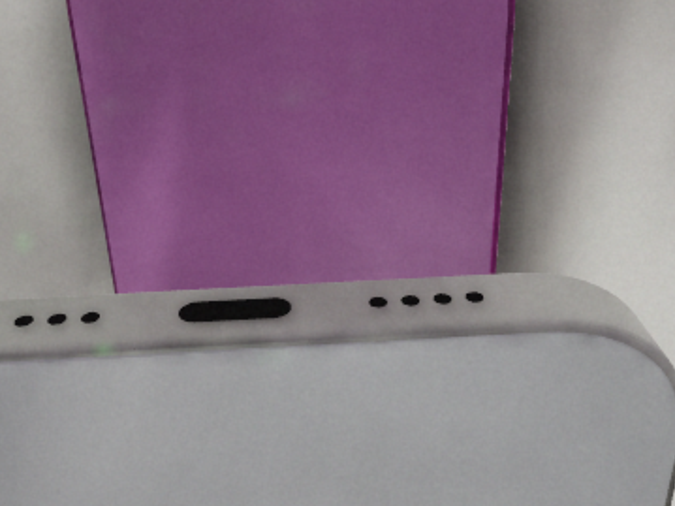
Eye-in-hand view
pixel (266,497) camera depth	6.4 cm
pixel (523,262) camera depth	15.4 cm
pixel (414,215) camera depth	13.0 cm
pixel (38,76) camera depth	14.5 cm
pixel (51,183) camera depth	15.8 cm
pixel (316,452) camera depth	6.2 cm
